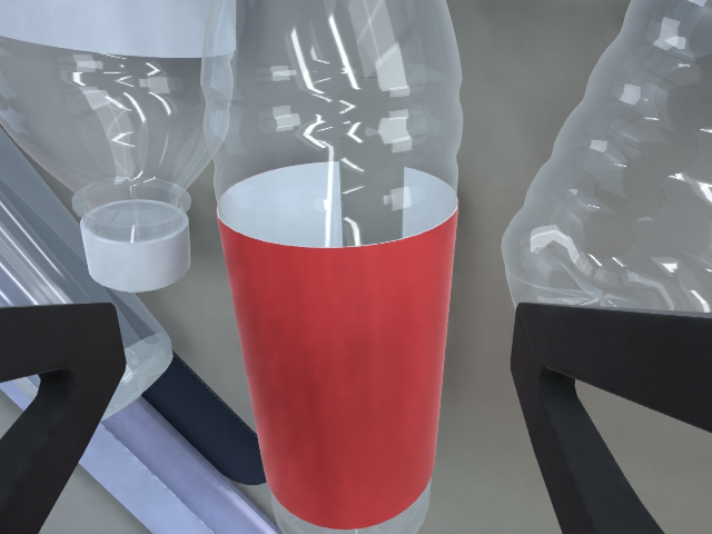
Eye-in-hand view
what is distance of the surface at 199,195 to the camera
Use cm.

17.4

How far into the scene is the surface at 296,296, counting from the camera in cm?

10.1

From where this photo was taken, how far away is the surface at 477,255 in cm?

14.8

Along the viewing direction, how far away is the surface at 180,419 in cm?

24.8

